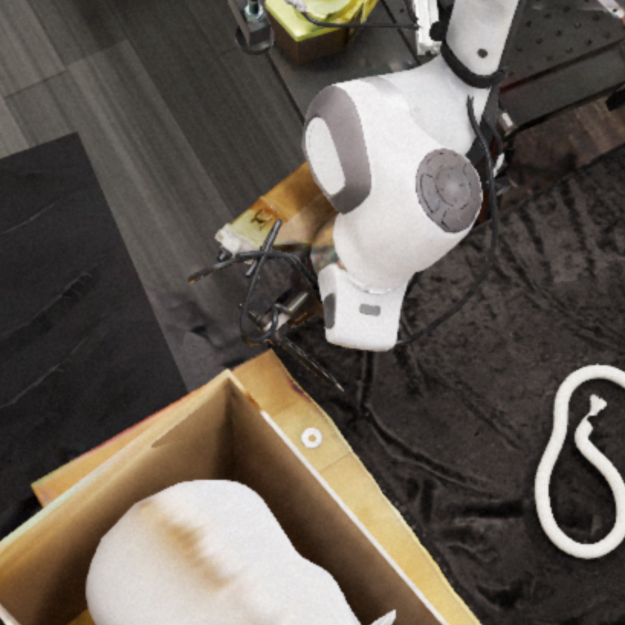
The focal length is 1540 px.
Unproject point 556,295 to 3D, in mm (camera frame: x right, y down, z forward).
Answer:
(266, -18, 1668)

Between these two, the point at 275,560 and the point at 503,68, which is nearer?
the point at 275,560

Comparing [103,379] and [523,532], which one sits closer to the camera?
[523,532]

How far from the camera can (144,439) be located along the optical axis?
50.13 inches

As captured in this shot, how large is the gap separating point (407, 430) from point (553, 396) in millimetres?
162

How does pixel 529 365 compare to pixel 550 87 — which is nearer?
pixel 529 365

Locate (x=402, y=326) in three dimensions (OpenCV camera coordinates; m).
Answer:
(0.097, 0.015, 1.651)

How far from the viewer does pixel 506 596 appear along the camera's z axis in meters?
1.535

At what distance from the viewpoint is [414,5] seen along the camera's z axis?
1.747 metres

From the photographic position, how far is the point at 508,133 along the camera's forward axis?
1679mm

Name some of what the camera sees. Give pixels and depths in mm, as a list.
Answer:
- white rope [619, 529]: 1558 mm

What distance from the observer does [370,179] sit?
1.306m

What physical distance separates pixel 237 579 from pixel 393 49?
770 millimetres

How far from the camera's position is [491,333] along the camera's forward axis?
1653mm

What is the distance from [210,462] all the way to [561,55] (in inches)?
25.80

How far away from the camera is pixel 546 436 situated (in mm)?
1610

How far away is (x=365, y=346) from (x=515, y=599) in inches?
13.13

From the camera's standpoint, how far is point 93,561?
1283mm
